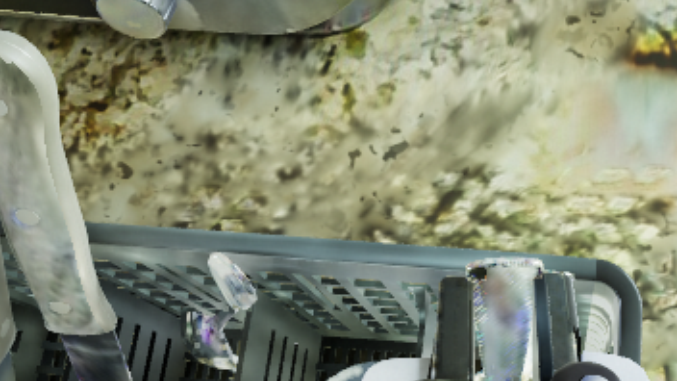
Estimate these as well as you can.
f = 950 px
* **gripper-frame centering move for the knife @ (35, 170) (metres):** 0.113 left, 0.019 up
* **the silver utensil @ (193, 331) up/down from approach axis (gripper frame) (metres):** 0.083 down
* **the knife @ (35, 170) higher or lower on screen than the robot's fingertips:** higher
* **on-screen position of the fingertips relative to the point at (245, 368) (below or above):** above
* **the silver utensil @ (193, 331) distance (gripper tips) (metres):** 0.188
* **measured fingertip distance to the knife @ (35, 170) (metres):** 0.121
